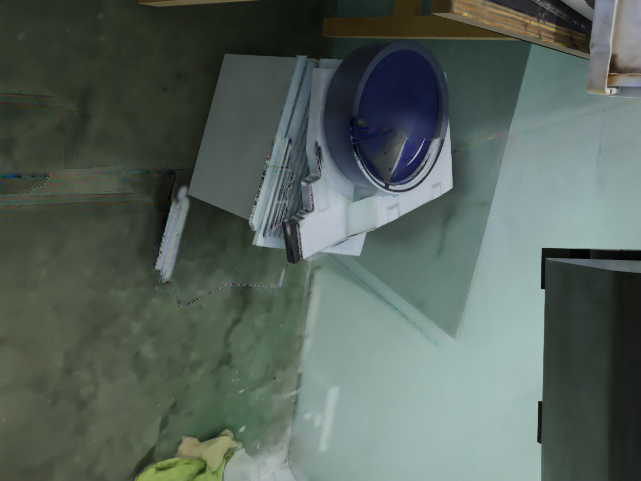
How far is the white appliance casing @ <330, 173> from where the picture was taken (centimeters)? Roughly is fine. 98 centimeters.
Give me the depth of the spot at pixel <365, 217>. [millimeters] 1012 millimeters.
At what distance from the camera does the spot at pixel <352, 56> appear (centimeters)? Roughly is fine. 92 centimeters.
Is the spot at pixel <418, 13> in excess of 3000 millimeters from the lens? No.
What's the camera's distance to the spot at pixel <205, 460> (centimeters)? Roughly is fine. 144 centimeters.
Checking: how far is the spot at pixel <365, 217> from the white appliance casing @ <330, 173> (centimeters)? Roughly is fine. 10 centimeters.
